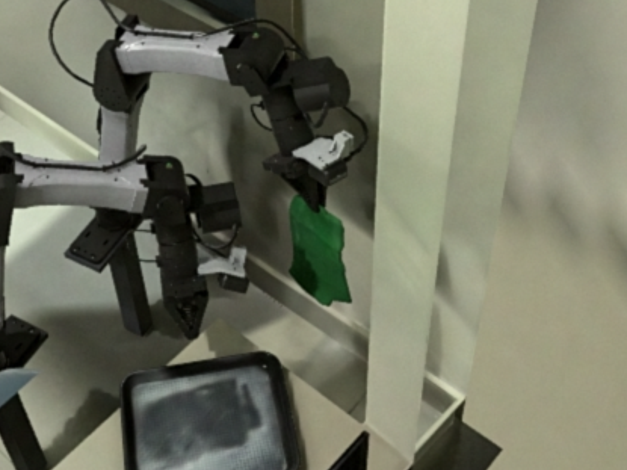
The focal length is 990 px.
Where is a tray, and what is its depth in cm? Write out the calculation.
Pixel: (160, 419)
Edges: (122, 439), (291, 412)
Apparent size = sqrt((291 - 122)^2 + (439 - 412)^2) = 171 px
Real size: about 24.9 cm
Distance from the camera = focal length * real size / apparent size = 990 * 24.9 / 171 = 144.2 cm
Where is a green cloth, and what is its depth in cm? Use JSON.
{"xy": [315, 265], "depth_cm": 157.9}
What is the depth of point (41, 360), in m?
2.023
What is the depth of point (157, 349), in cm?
201.8
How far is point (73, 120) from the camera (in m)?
2.326
